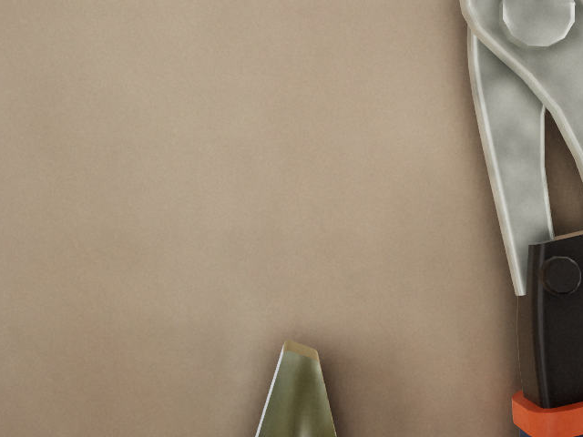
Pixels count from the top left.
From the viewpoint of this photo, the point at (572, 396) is 13.6 cm away.
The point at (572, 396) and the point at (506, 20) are 7.6 cm apart.
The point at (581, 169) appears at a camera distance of 14.3 cm.
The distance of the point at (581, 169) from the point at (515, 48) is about 2.9 cm.
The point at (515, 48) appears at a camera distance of 14.2 cm.
